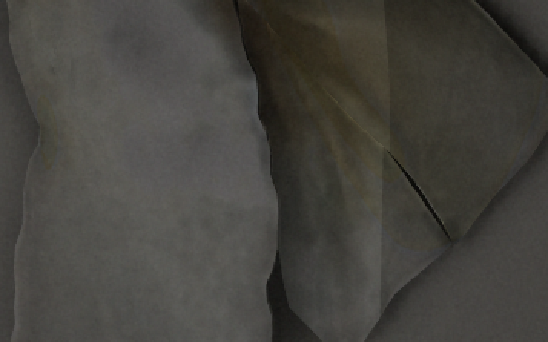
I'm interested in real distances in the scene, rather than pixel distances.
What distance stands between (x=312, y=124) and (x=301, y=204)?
0.045 ft

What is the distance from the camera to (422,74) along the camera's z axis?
0.32m

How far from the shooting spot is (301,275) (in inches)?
13.18

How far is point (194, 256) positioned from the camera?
0.32 metres

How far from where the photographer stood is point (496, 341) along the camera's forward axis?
1.110ft

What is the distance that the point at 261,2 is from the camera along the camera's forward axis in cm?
32.0

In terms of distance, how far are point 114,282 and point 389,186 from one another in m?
0.05

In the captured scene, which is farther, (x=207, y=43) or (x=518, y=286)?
(x=518, y=286)

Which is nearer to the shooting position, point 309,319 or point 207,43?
point 207,43

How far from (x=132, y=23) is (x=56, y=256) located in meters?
0.04

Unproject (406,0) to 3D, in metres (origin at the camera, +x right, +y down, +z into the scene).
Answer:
(0.021, -0.028, 0.324)

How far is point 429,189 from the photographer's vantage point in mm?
328

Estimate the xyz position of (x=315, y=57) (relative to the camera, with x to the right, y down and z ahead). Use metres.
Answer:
(0.007, -0.018, 0.321)

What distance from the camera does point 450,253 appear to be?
33.8cm

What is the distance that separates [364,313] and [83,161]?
5.4cm

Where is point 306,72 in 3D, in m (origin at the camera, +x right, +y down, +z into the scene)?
(0.005, -0.016, 0.324)

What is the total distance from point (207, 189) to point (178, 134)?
10 mm

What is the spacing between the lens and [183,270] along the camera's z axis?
1.058 ft

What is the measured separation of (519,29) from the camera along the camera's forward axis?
13.18 inches

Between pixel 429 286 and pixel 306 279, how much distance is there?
0.069 ft
